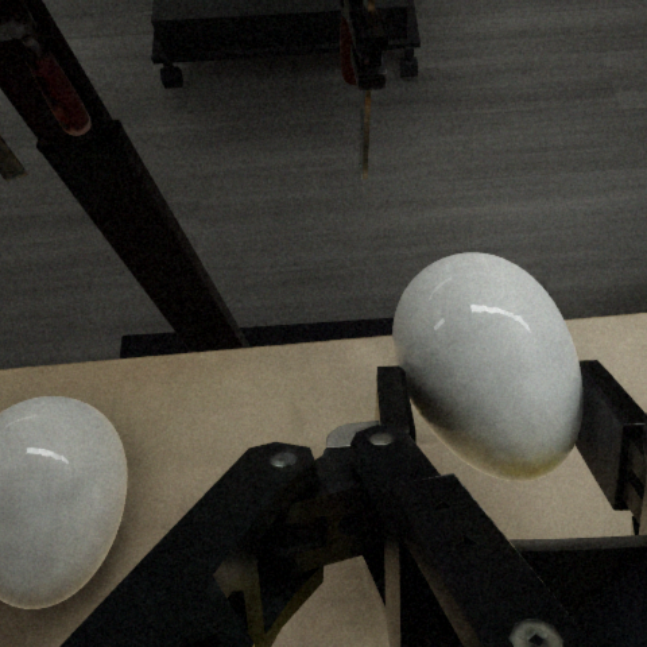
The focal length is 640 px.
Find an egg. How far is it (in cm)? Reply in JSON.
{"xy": [472, 380], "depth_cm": 14.8}
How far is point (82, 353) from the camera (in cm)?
124.9
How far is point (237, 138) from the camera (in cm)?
149.4
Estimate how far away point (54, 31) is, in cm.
53.4
